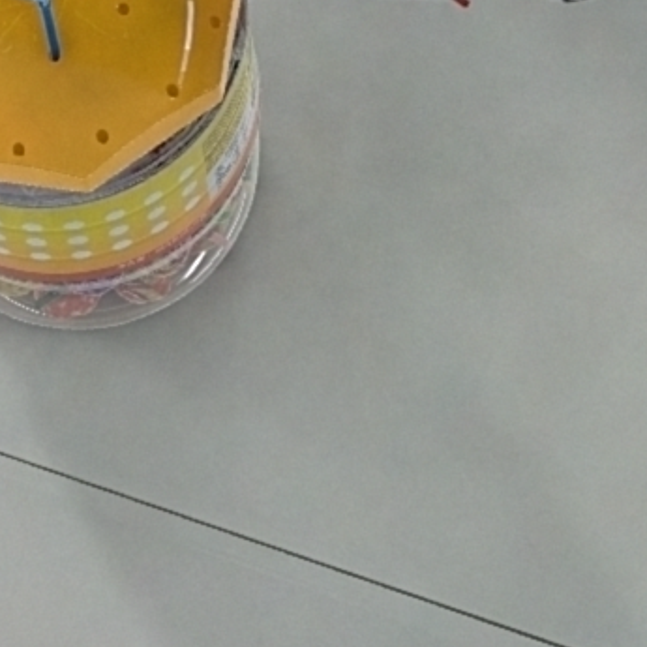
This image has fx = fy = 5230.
1. How far away from the viewer does pixel (282,467) sit? Spell it out.
two hundred two centimetres
2. distance from camera to pixel (291,336)? Spell it out.
two hundred three centimetres
3. How far apart are pixel (49,27) and pixel (240,466) in real space, point to point? Spell it out.
twenty-six centimetres
4. In the actual world, pixel (255,278) is how far from pixel (291,336)? Spell it out.
three centimetres
5. dist pixel (601,582) to pixel (282,467)? Spell it out.
thirteen centimetres
6. How far into the scene is pixel (255,278), counting from the camera? Spell it out.
two hundred four centimetres
7. Pixel (240,466) — depth? Spell it out.
two hundred two centimetres
8. How far does pixel (49,27) lie from the point of view of this shot? Spell it out.
one hundred eighty-two centimetres
